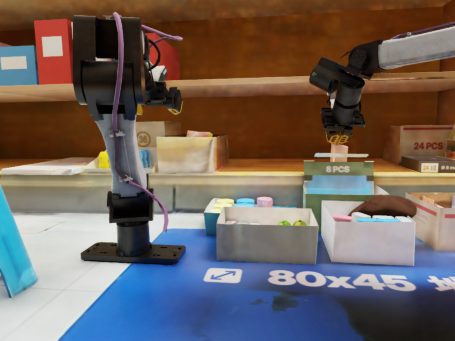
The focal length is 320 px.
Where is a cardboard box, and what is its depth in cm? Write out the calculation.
Pixel: (212, 160)
Opposite edges: (192, 137), (192, 173)
Apparent size = 173 - 137 = 36 px
True size ≈ 10.4 cm
Distance = focal length × true size / apparent size = 320 × 10.4 / 36 = 92.4 cm
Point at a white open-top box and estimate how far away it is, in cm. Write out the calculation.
Pixel: (378, 235)
Opposite edges: (321, 230), (414, 235)
Apparent size = √((414 - 321)² + (235 - 230)²) = 93 px
True size ≈ 18.4 cm
Distance = focal length × true size / apparent size = 320 × 18.4 / 93 = 63.3 cm
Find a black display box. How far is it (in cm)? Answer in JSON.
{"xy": [428, 164], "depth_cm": 86.4}
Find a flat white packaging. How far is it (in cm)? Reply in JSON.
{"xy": [65, 169], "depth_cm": 92.2}
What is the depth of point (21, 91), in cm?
98.1
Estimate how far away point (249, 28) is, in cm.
124.2
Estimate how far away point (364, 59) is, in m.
0.691
